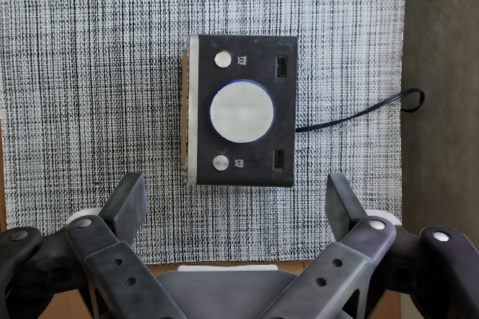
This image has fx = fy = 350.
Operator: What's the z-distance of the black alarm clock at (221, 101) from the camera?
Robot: around 21.3 centimeters
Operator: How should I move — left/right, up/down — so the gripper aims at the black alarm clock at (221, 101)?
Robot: left 1.0 centimeters / up 2.6 centimeters
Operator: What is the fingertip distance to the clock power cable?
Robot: around 11.8 centimeters
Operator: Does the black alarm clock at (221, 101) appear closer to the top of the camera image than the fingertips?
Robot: yes
